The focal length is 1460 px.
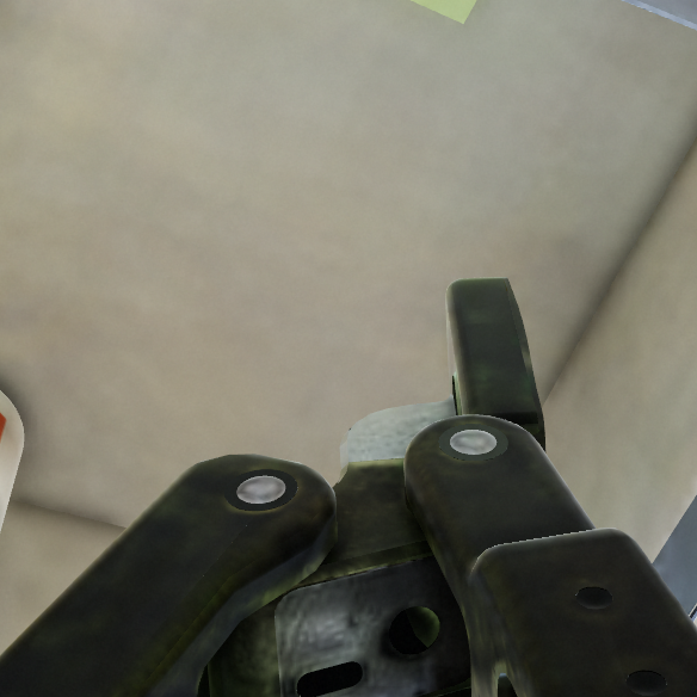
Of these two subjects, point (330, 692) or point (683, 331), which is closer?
point (330, 692)

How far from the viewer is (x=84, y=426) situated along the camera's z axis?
450mm

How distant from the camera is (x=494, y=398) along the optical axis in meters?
0.138

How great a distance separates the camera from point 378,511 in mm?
127

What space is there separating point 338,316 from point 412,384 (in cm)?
3.4

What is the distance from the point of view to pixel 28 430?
45.1 centimetres

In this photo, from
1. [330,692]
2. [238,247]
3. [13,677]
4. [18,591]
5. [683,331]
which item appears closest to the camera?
[13,677]

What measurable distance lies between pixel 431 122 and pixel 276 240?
5.7 cm

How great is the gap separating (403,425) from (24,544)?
0.341m

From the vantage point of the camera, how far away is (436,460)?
0.402ft

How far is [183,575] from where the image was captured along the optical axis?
110mm

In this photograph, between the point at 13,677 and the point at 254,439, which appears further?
the point at 254,439

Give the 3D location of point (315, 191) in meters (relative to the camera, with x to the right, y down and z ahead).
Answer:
(-0.009, -0.043, 0.394)

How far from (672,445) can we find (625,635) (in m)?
0.271

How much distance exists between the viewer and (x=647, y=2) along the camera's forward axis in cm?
23.4

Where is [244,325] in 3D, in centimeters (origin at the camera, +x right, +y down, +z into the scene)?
(-3.0, -0.7, 42.4)

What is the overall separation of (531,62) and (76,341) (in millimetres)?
157

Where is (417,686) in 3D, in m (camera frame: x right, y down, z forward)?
(0.006, 0.029, 0.127)

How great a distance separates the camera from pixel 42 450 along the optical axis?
0.456 metres

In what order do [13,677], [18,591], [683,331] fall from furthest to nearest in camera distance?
[18,591] > [683,331] > [13,677]

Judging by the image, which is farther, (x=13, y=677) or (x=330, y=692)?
(x=330, y=692)

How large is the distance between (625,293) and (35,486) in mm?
196

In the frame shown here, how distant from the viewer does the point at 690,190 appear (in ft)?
1.244
